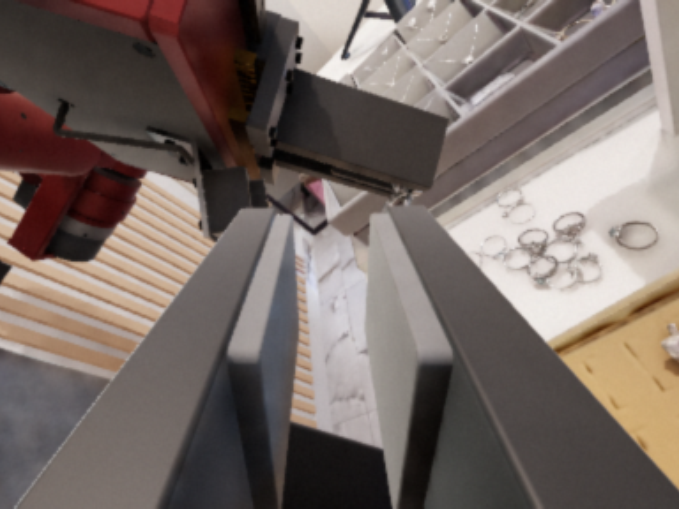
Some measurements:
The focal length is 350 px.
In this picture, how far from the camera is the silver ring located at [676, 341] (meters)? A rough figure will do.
0.16 m

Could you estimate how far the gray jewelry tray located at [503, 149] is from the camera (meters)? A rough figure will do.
0.32 m

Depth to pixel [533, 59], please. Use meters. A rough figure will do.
0.31 m

